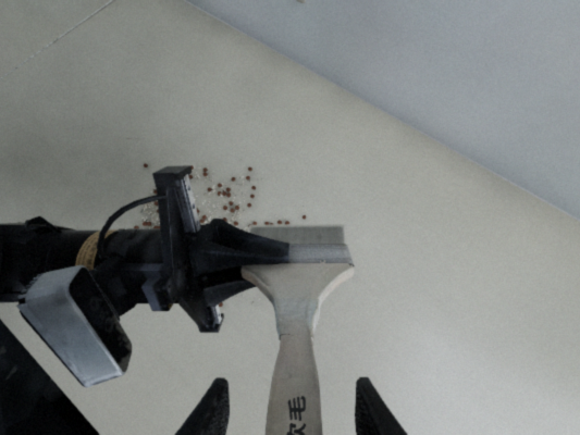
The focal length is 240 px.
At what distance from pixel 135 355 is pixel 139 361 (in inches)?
0.47

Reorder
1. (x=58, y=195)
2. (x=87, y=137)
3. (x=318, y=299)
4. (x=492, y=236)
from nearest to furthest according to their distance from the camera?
(x=318, y=299)
(x=492, y=236)
(x=58, y=195)
(x=87, y=137)

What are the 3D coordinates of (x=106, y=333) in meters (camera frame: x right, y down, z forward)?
(-0.107, 0.067, 0.139)

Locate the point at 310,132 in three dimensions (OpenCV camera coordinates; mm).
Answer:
(41, -170, 466)

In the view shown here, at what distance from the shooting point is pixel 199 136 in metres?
0.471

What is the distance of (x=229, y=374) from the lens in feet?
1.133

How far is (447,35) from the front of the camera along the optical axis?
31.3 cm

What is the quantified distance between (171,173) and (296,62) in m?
0.485

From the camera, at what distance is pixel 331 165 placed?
1.450 ft

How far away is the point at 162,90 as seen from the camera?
0.509m

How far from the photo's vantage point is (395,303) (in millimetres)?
366

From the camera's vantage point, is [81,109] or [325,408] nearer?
[325,408]

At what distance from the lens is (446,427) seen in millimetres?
317

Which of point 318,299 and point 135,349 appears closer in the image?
point 318,299

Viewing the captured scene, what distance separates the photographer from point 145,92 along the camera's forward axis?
509 mm

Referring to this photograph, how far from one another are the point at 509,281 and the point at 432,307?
5.31 inches

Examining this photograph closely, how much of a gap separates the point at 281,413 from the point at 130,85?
0.655m
